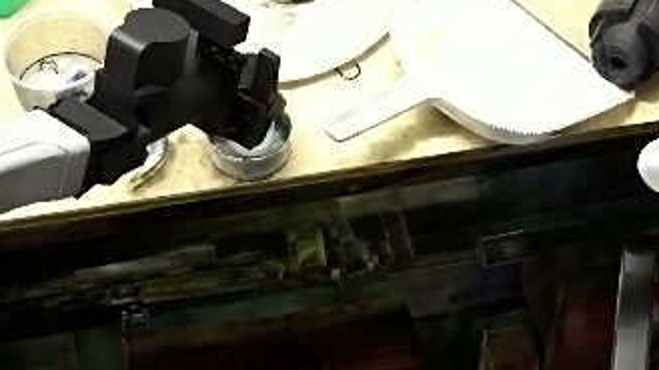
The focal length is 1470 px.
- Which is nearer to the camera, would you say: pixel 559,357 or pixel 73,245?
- Pixel 73,245.
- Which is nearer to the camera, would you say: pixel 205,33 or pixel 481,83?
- Pixel 205,33.
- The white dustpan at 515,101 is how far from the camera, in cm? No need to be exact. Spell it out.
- One hundred fifty-five centimetres.
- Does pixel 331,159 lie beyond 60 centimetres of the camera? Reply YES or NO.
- YES.
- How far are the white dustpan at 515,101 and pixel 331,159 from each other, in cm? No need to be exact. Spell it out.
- Twenty-one centimetres.
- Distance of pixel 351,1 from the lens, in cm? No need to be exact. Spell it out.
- One hundred sixty-one centimetres.
